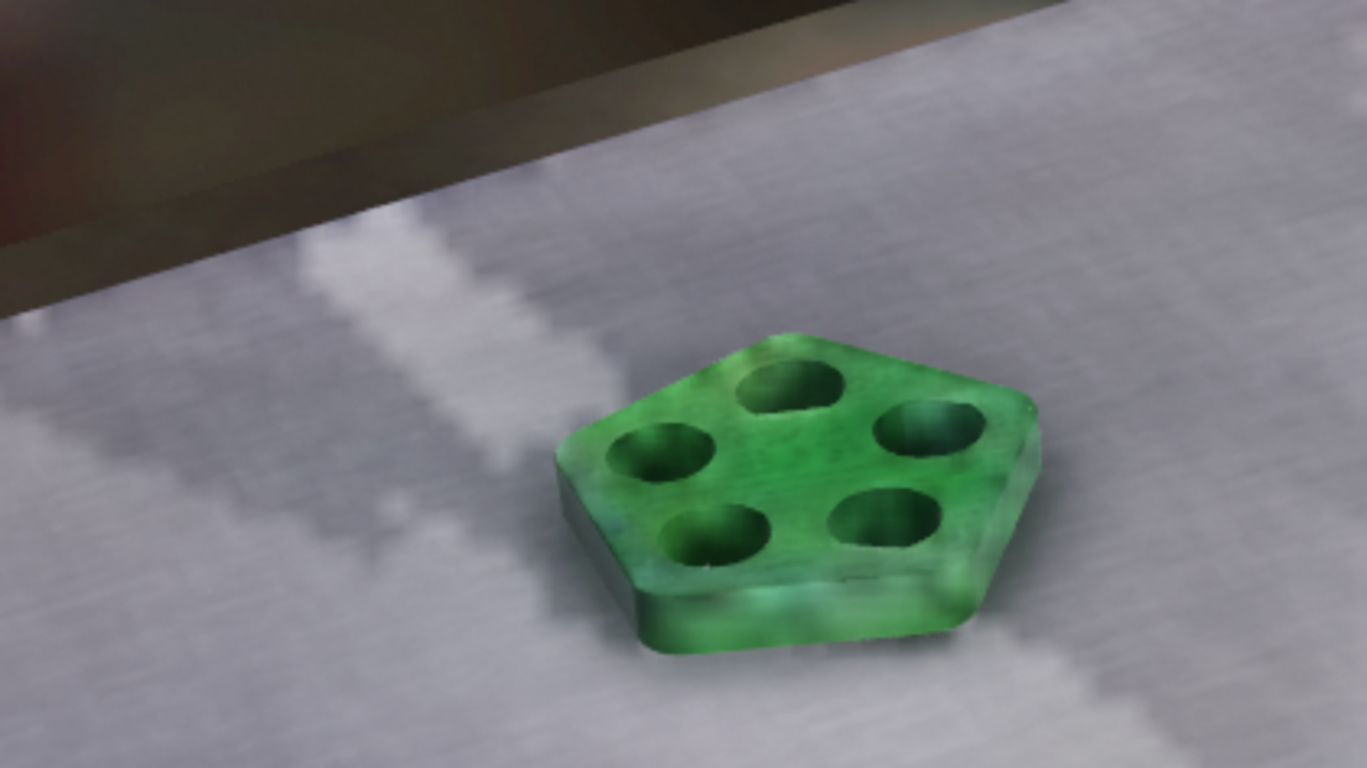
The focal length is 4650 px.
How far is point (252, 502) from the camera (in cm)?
53.6
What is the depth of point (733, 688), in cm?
49.4
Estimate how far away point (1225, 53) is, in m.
0.586
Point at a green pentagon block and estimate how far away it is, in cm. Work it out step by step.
Pixel: (792, 496)
Endpoints: (560, 510), (1041, 466)
Size in pixels = sqrt((1041 - 560)^2 + (510 - 466)^2) = 483 px
True size ≈ 5.3 cm
Depth = focal length * true size / size in pixels = 4650 * 5.3 / 483 = 51.0 cm
